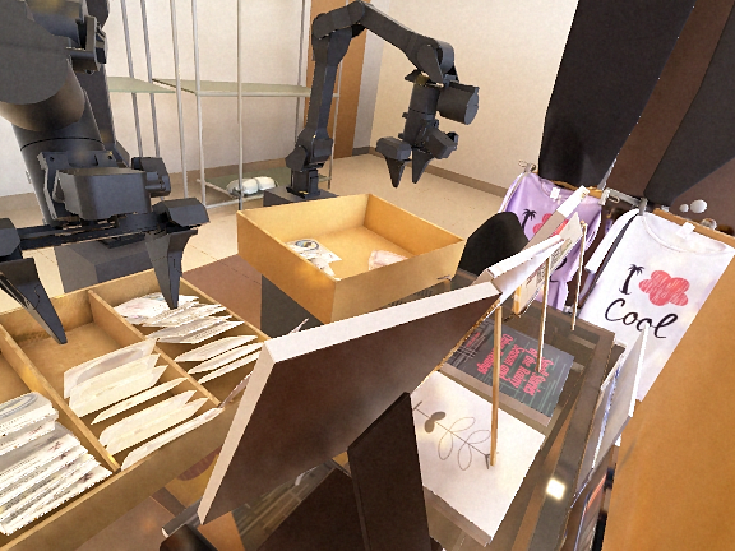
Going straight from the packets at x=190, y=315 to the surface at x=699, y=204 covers 143.1 centimeters.
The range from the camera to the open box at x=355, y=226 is 91.3 centimeters.
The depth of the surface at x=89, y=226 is 35.5 centimeters.
